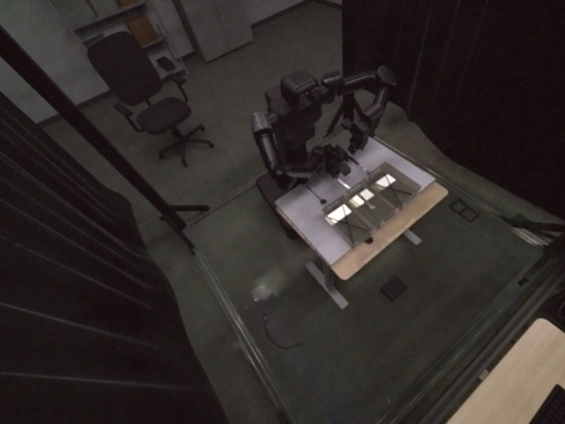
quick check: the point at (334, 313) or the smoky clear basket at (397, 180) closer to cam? The smoky clear basket at (397, 180).
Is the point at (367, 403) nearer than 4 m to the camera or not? Yes.
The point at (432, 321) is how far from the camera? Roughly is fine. 1.7 m.
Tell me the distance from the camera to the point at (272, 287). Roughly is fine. 2.0 m.
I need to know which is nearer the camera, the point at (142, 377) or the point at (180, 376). The point at (142, 377).
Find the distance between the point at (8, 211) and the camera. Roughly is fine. 1.0 m.
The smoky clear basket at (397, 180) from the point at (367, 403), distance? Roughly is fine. 1.3 m.
